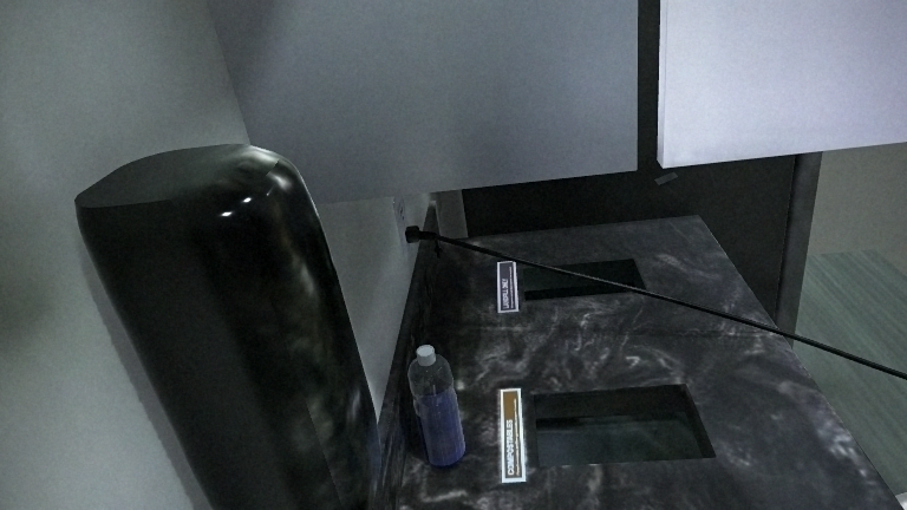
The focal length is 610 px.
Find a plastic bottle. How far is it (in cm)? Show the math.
Pixel: (424, 380)
Endpoints: (415, 415), (457, 406)
Apparent size = √((457 − 415)² + (415 − 406)²) = 43 px
True size ≈ 5.7 cm
Depth = focal length × true size ÷ apparent size = 610 × 5.7 ÷ 43 = 80.9 cm
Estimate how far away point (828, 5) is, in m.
0.42
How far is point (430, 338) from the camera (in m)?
1.11
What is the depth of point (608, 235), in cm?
136.3
